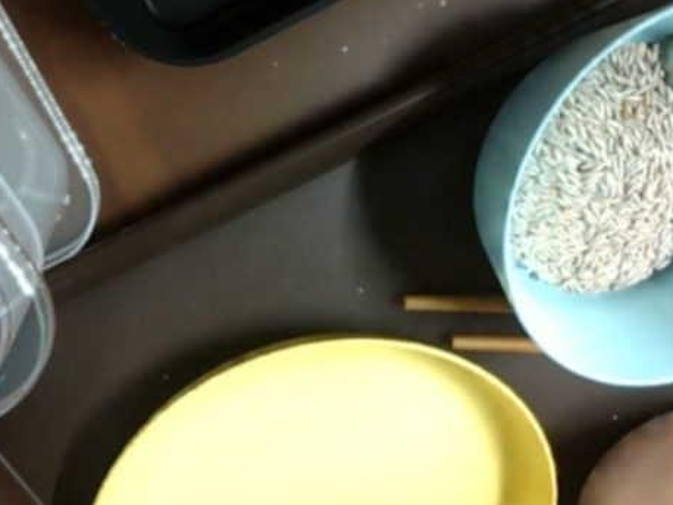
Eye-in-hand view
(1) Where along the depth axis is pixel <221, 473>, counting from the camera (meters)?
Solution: about 0.240 m
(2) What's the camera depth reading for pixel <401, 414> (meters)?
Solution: about 0.249 m
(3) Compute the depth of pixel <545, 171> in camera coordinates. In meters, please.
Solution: about 0.212 m
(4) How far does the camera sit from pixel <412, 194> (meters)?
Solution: about 0.219 m
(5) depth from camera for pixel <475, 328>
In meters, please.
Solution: about 0.245 m
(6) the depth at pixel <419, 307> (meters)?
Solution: about 0.229 m
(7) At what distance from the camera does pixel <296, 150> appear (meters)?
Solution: about 0.189 m
